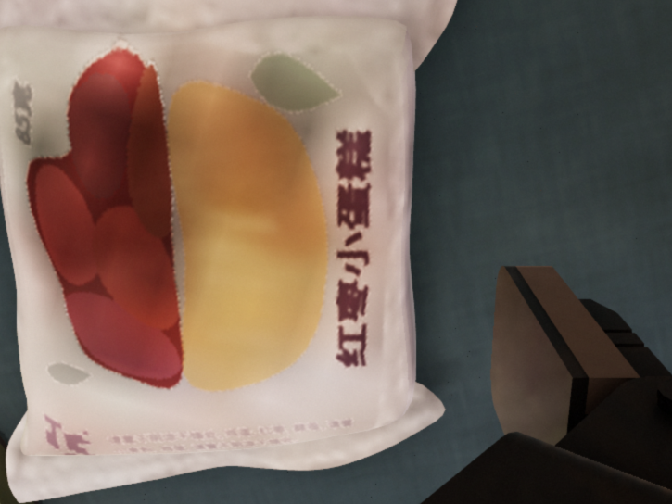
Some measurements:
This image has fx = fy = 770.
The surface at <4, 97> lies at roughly 6 inches from the camera.
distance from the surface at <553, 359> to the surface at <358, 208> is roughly 3 inches
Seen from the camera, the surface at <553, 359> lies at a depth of 3 inches.
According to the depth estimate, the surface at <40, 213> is 6 inches from the camera.
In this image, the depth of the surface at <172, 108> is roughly 6 inches.
